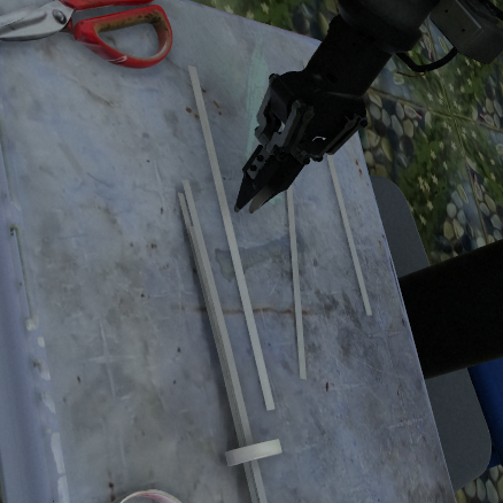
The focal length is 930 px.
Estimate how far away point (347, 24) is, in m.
0.674
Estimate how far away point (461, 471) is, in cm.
132.6
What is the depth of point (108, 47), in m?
0.723
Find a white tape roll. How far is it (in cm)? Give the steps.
Location: (246, 453)
Endpoints: (226, 459), (280, 445)
Size in the image = sqrt((280 - 226)^2 + (459 - 445)^2) = 56 px
Actual size ≈ 4.0 cm
Depth = focal length * actual size / size in the image = 930 * 4.0 / 56 = 66.4 cm
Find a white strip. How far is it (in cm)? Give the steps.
Location: (192, 74)
Endpoints: (192, 66), (271, 409)
Size in the image = sqrt((271 - 192)^2 + (409 - 66)^2) = 352 px
Actual size ≈ 29.8 cm
Depth = focal length * actual size / size in the image = 930 * 29.8 / 352 = 78.7 cm
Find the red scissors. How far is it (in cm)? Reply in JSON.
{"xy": [29, 17], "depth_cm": 67.9}
